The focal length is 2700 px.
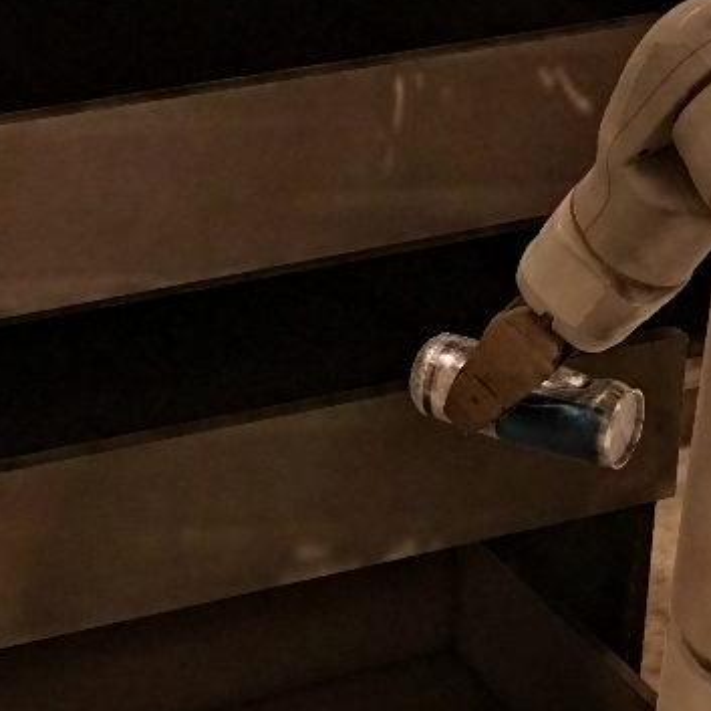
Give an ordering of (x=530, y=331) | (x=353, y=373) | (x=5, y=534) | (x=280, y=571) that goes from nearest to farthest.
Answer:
(x=530, y=331) < (x=5, y=534) < (x=280, y=571) < (x=353, y=373)

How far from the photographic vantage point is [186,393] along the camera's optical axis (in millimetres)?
2021

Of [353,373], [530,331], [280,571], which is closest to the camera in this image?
[530,331]

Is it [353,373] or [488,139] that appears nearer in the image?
[488,139]

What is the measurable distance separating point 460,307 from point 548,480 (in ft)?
0.79

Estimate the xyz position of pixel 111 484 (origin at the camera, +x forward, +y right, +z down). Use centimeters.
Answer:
(167.9, -15.2, 8.0)

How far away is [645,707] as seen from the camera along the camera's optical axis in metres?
1.91

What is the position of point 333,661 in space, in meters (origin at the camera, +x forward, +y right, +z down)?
(2.125, -0.017, 0.241)

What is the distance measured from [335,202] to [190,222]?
9.9 centimetres

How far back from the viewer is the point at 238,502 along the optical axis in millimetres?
1731

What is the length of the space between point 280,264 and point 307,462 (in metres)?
0.15

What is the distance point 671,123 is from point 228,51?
672mm

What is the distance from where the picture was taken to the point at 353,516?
1.78 meters

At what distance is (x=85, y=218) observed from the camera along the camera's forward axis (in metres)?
1.59

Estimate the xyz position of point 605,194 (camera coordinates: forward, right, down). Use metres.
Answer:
(1.454, 0.134, -0.087)

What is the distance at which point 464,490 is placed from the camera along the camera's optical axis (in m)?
1.82

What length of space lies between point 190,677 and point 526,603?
0.26 meters

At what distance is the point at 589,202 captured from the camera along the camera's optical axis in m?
1.47

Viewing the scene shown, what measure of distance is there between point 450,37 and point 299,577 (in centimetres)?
44.8

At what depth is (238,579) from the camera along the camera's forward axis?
175.7 cm

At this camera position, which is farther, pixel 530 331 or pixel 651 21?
pixel 651 21

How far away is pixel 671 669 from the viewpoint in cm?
123.4
